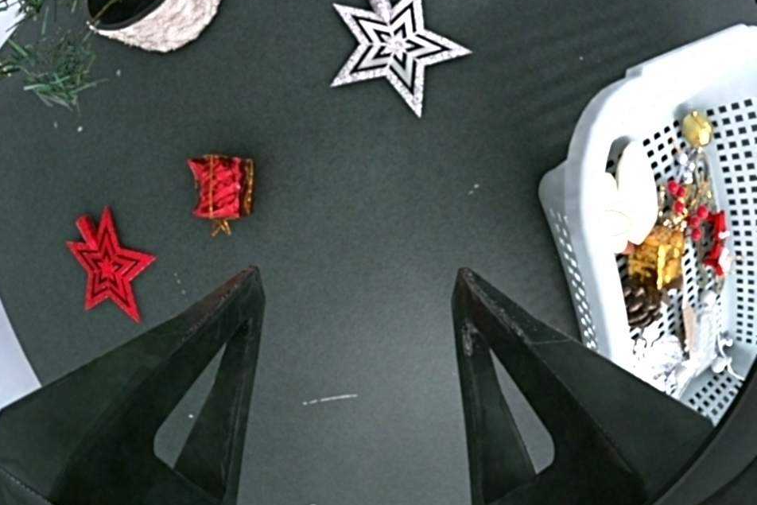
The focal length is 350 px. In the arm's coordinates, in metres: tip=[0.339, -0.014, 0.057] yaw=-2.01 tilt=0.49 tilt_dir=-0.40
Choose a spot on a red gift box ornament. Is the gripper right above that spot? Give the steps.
Red gift box ornament: at (215, 181)
Where the gripper would land: (364, 234)
Offset right in the image ≈ -0.082 m
Offset up in the image ≈ 0.033 m
Image right, in the arm's axes = (cos(yaw), sin(yaw)) = (cos(-2.01), sin(-2.01)) = (-0.425, -0.905)
Image up, in the arm's axes = (-sin(yaw), cos(yaw)) = (0.905, -0.425)
Move = offset right · image right + offset up · image up = -0.082 · (-0.425, -0.905) + 0.033 · (0.905, -0.425) = (0.065, 0.060) m
Target = tip + move = (0.339, -0.014) + (0.065, 0.060) = (0.404, 0.046) m
Length of the move = √(0.065² + 0.060²) = 0.088 m
Lined up (within 0.02 m)? 0.088 ≥ 0.02, so no
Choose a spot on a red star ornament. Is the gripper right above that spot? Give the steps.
Red star ornament: at (93, 240)
Where the gripper would land: (364, 234)
Offset right in the image ≈ -0.208 m
Offset up in the image ≈ -0.006 m
Image right, in the arm's axes = (cos(yaw), sin(yaw)) = (cos(-2.01), sin(-2.01)) = (-0.425, -0.905)
Image up, in the arm's axes = (-sin(yaw), cos(yaw)) = (0.905, -0.425)
Move = offset right · image right + offset up · image up = -0.208 · (-0.425, -0.905) + (-0.006) · (0.905, -0.425) = (0.083, 0.191) m
Target = tip + move = (0.339, -0.014) + (0.083, 0.191) = (0.422, 0.177) m
Length of the move = √(0.083² + 0.191²) = 0.208 m
Lined up (within 0.02 m)? 0.208 ≥ 0.02, so no
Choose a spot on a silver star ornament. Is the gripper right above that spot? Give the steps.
Silver star ornament: at (384, 13)
Where the gripper would land: (364, 234)
Offset right in the image ≈ 0.014 m
Offset up in the image ≈ 0.142 m
Image right, in the arm's axes = (cos(yaw), sin(yaw)) = (cos(-2.01), sin(-2.01)) = (-0.425, -0.905)
Image up, in the arm's axes = (-sin(yaw), cos(yaw)) = (0.905, -0.425)
Move = offset right · image right + offset up · image up = 0.014 · (-0.425, -0.905) + 0.142 · (0.905, -0.425) = (0.123, -0.073) m
Target = tip + move = (0.339, -0.014) + (0.123, -0.073) = (0.462, -0.087) m
Length of the move = √(0.123² + (-0.073)²) = 0.143 m
Lined up (within 0.02 m)? 0.143 ≥ 0.02, so no
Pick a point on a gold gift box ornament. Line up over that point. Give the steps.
Gold gift box ornament: at (645, 262)
Where the gripper would land: (364, 234)
Offset right in the image ≈ 0.199 m
Offset up in the image ≈ -0.016 m
Image right, in the arm's axes = (cos(yaw), sin(yaw)) = (cos(-2.01), sin(-2.01)) = (-0.425, -0.905)
Image up, in the arm's axes = (-sin(yaw), cos(yaw)) = (0.905, -0.425)
Move = offset right · image right + offset up · image up = 0.199 · (-0.425, -0.905) + (-0.016) · (0.905, -0.425) = (-0.099, -0.173) m
Target = tip + move = (0.339, -0.014) + (-0.099, -0.173) = (0.240, -0.187) m
Length of the move = √((-0.099)² + (-0.173)²) = 0.199 m
Already lined up (within 0.02 m)? 0.199 ≥ 0.02, so no
